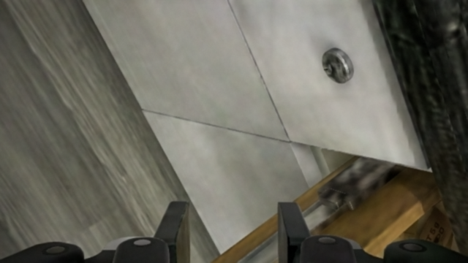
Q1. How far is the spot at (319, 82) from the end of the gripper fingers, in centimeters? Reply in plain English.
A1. Distance from the claw tips to the spot at (319, 82) is estimated at 20.4 cm.

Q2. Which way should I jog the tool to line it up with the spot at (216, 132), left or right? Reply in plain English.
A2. The side of the gripper that the spot at (216, 132) is on is the left.

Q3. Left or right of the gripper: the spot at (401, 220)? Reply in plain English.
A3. Compared with the jaws, the spot at (401, 220) is off to the right.

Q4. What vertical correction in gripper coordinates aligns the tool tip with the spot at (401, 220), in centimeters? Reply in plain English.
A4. The up/down move of the end effector in its own frame that lines it up with the spot at (401, 220) is 4.7 cm down.

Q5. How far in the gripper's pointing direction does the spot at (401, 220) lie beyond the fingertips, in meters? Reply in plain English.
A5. Along where the gripper points, the separation between its tips and the spot at (401, 220) is 0.154 m.

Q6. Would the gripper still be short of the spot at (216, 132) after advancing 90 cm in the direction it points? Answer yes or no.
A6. no

